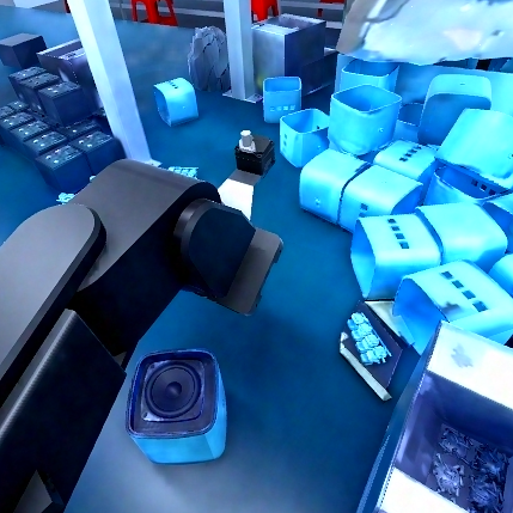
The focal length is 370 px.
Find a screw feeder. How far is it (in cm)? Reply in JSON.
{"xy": [452, 367], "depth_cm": 20.9}
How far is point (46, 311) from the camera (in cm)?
13.7
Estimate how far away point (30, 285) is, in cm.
14.4
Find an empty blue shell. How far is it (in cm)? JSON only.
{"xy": [390, 237], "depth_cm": 38.4}
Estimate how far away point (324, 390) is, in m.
0.350
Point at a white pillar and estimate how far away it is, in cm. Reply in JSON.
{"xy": [96, 38], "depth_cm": 52.7}
